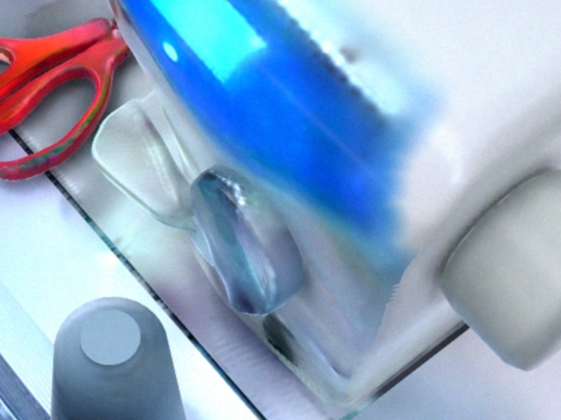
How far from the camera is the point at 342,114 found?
50.5 cm

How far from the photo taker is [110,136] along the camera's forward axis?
0.620m

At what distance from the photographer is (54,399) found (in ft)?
1.938

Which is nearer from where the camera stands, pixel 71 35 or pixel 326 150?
pixel 326 150

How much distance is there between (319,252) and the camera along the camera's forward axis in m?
0.537

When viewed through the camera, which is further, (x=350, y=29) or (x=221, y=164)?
(x=221, y=164)

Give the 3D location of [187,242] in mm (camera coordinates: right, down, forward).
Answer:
(-48, 17, 705)

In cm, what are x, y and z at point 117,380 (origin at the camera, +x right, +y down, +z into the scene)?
(-6.7, 7.0, 55.8)

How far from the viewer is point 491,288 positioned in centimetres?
51.3

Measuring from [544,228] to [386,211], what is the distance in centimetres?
6.0

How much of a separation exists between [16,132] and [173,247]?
0.359 feet

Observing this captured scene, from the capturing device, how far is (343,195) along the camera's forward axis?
0.509 m

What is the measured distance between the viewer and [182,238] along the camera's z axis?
706 mm

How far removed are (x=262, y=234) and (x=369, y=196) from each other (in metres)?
0.060

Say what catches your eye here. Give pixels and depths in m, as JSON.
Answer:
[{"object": "pale thread cone", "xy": [124, 396], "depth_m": 0.556}, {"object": "red handled scissors", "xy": [105, 56], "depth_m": 0.743}]

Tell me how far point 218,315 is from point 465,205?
0.727 feet

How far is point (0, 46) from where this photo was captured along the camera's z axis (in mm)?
744

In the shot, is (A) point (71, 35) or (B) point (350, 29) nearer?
(B) point (350, 29)
